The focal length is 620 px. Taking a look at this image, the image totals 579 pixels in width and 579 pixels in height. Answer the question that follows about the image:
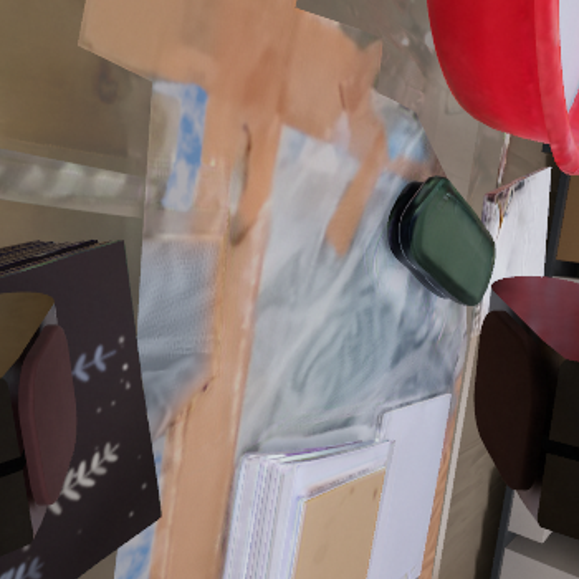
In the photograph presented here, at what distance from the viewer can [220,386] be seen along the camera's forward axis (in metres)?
0.38

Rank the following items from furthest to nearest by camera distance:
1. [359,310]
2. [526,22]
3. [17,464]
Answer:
[359,310], [526,22], [17,464]

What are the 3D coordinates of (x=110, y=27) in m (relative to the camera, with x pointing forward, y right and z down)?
(0.273, -0.081, -0.118)

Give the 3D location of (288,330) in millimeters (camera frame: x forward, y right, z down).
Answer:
(428, -1, 28)

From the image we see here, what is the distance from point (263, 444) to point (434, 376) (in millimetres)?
294

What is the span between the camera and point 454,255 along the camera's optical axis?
56.7 cm

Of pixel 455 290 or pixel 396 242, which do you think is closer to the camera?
pixel 396 242

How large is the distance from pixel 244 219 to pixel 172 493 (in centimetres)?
16.7

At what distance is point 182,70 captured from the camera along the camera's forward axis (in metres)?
0.31

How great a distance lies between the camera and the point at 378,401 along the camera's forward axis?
0.56 metres

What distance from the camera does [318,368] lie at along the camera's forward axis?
0.47 metres

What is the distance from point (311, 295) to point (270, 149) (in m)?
0.11

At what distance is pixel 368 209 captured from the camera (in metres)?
0.49

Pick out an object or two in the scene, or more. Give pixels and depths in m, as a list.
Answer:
- green rounded block [457, 242]: 0.569 m

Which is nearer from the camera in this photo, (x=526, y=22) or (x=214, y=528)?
(x=214, y=528)

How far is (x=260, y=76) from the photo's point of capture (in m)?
0.36

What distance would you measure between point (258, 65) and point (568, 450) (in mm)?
303

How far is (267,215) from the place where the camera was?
0.39 m
